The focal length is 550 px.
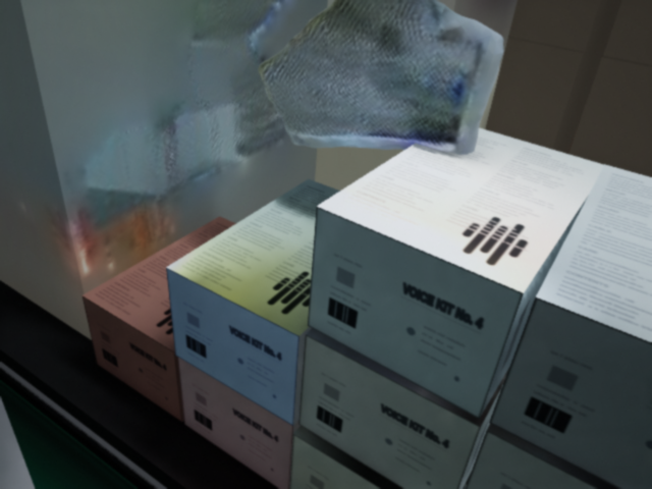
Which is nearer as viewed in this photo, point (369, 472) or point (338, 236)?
point (338, 236)

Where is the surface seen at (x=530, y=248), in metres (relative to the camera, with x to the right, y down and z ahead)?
(0.130, 0.002, 0.350)

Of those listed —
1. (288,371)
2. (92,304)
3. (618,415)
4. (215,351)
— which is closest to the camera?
(618,415)

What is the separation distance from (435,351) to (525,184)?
0.154 metres

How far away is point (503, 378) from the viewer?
0.406 meters

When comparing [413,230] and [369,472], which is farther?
[369,472]

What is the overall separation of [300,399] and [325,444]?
4.4 centimetres

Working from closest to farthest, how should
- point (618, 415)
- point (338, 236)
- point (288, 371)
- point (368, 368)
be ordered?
point (618, 415) < point (338, 236) < point (368, 368) < point (288, 371)

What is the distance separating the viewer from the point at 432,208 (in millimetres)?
383

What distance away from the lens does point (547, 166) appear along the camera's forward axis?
45.7cm

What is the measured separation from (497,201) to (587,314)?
0.405ft

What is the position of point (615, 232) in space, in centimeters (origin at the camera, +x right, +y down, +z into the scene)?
(19.7, -0.8, 37.4)

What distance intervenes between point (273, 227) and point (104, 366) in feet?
0.958

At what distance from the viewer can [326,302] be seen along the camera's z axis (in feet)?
1.341

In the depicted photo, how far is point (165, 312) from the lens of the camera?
1.974 feet

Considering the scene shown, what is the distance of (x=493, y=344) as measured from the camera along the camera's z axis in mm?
337

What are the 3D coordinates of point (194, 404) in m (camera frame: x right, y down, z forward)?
(-0.139, 0.169, 0.579)

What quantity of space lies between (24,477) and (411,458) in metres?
0.314

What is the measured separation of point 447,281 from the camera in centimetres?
33.7

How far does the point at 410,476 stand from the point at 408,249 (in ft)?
0.660

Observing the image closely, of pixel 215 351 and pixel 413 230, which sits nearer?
pixel 413 230

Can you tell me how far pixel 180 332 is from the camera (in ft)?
1.714

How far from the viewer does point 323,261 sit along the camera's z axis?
0.392 meters
